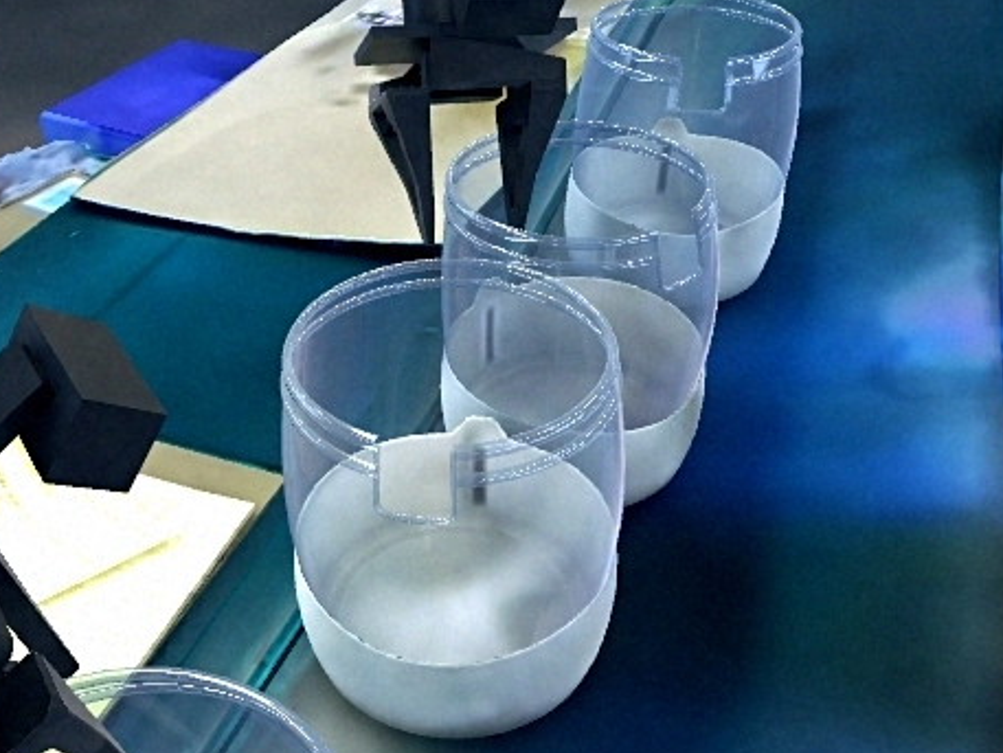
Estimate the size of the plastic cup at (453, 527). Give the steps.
Physical size: about 23.3 cm
Edges: (453, 259), (453, 737)
Size in the image = 737 - 259 = 478 px
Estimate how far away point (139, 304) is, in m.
0.795
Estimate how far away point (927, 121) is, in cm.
100.5
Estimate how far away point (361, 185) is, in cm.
91.1
